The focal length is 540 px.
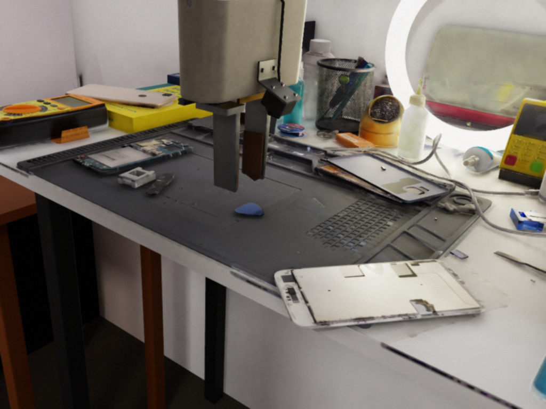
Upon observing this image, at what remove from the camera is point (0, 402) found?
1334 millimetres

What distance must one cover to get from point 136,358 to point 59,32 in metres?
0.877

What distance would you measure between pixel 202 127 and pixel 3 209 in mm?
333

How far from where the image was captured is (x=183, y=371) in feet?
4.830

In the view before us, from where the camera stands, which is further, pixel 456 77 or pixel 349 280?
pixel 456 77

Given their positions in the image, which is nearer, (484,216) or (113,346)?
(484,216)

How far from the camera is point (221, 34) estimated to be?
17.14 inches

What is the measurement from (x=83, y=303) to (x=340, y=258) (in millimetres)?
1300

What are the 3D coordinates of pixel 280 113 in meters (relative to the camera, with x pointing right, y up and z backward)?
(0.006, 0.082, -0.490)

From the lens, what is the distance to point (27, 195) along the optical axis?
0.881 m

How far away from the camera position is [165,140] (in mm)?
737

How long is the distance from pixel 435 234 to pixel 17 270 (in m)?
1.188

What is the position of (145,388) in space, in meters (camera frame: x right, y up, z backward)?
(-0.329, -0.477, -1.406)

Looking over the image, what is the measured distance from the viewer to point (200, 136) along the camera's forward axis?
0.777 metres

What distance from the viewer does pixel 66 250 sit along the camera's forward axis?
857 mm

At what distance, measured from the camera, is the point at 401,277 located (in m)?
0.448

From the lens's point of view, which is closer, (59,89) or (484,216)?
(484,216)
